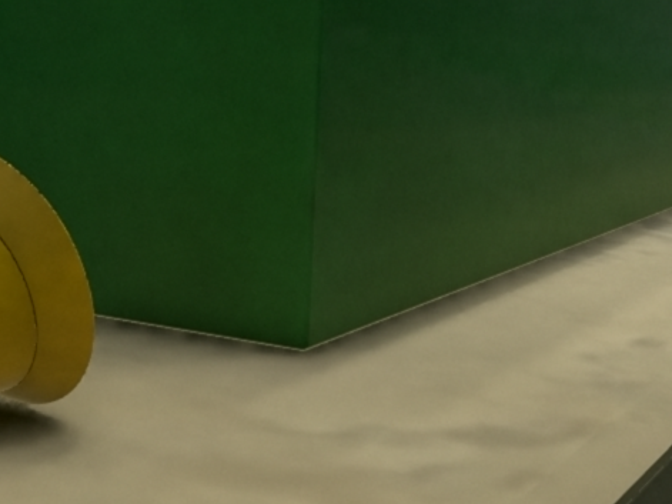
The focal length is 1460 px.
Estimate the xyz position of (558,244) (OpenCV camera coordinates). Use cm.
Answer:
(5.6, -0.2, 36.8)

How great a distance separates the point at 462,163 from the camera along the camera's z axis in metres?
0.304

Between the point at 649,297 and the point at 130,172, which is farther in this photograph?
the point at 649,297

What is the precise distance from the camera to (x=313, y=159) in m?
0.246

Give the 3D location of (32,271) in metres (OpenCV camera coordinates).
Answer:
(-0.040, 0.003, 0.191)

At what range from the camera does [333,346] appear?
25.9 centimetres

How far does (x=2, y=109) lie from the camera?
10.81 inches

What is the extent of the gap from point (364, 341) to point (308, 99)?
0.154 ft

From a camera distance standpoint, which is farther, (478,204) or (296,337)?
(478,204)

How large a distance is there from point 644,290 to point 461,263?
46 mm

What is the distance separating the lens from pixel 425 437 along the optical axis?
0.677 feet

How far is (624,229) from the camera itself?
0.422 metres

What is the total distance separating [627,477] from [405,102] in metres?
0.104

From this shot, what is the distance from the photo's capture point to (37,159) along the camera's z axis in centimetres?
27.2

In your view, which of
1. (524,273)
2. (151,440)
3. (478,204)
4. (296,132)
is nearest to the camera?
(151,440)

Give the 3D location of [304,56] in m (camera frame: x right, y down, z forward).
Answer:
(-0.005, -0.033, 0.244)

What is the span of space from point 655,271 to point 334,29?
0.452 ft

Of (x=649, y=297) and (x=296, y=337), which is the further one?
(x=649, y=297)

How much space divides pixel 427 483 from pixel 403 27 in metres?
0.110

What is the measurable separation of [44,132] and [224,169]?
39mm

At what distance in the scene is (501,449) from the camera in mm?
203

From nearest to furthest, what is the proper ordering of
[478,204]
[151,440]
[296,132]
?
[151,440] < [296,132] < [478,204]

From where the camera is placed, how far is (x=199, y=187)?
10.10 inches
